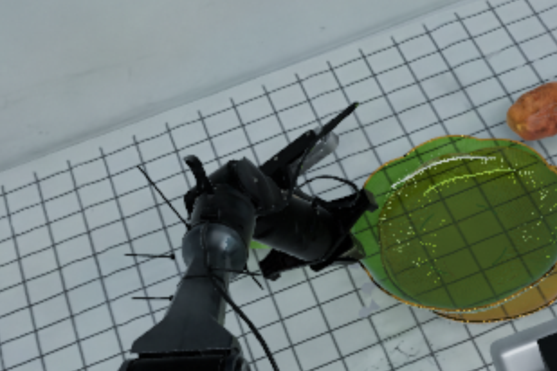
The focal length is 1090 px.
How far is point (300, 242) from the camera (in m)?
1.08
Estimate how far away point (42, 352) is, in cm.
131.3
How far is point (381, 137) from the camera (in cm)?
140.9
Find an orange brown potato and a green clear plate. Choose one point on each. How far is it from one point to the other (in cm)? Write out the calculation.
Orange brown potato: at (529, 123), depth ≈ 132.1 cm
Green clear plate: at (483, 224), depth ≈ 123.7 cm
Offset across the image ≈ 14.4 cm
Depth offset = 132.1 − 123.7 = 8.4 cm
Straight-line distance = √(offset across the image² + depth offset²) = √(14.4² + 8.4²) = 16.7 cm
